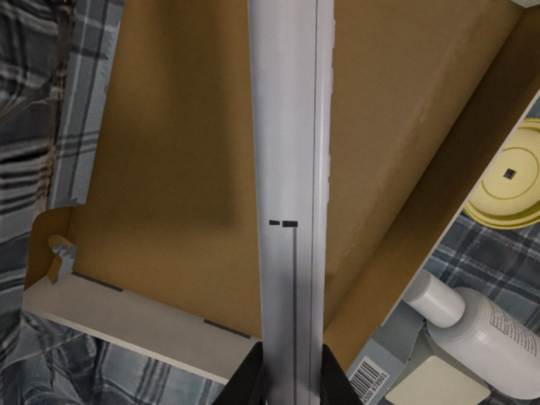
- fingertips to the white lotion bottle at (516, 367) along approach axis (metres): 0.059
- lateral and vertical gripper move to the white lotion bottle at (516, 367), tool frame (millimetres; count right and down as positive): 119, 58
